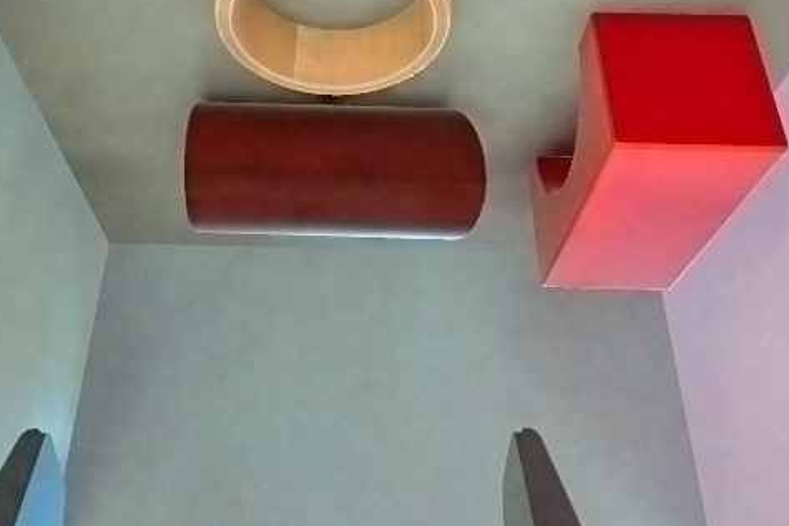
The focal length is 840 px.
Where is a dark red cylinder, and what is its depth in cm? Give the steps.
Location: (299, 178)
Endpoints: (184, 166), (486, 174)
Span in pixels = √((486 - 184)² + (174 - 166)²) = 302 px
Real span ≈ 6.0 cm
Distance = focal length · real span / span in pixels = 840 · 6.0 / 302 = 16.7 cm
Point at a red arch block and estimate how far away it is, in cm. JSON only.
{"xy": [646, 201], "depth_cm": 15.5}
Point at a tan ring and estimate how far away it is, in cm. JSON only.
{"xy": [268, 48], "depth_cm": 15.4}
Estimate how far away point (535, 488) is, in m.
0.090
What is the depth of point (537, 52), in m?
0.168
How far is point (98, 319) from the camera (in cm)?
23.4
